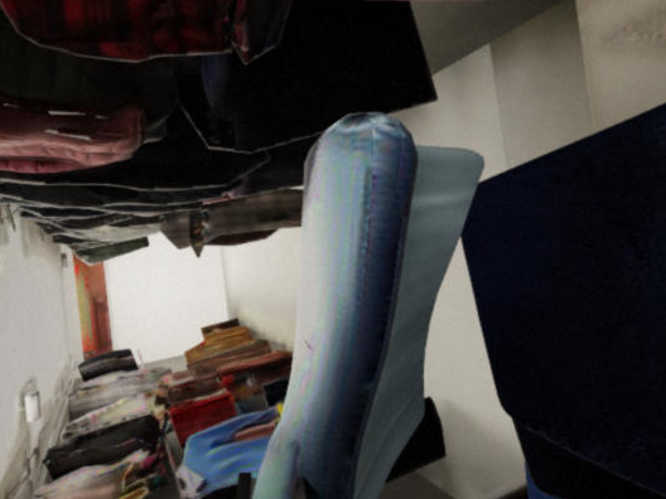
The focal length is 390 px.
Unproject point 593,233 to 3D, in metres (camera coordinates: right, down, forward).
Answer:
(0.162, -0.014, 0.298)

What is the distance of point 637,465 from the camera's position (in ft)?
0.900

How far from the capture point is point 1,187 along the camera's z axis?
1.018 meters

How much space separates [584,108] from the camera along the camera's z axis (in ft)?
5.714

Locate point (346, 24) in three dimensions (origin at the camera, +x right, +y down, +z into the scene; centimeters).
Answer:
(0.6, -71.0, 119.8)

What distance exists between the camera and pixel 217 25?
704 millimetres

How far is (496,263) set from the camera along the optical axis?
348mm

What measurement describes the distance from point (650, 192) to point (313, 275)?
0.839 ft

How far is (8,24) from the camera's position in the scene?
61.1cm

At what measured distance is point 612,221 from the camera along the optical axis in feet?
0.962

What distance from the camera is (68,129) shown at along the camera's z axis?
0.730m

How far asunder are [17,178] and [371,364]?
1288 mm

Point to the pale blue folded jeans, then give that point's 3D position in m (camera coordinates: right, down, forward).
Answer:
[363,310], at (0.005, 0.015, 0.105)
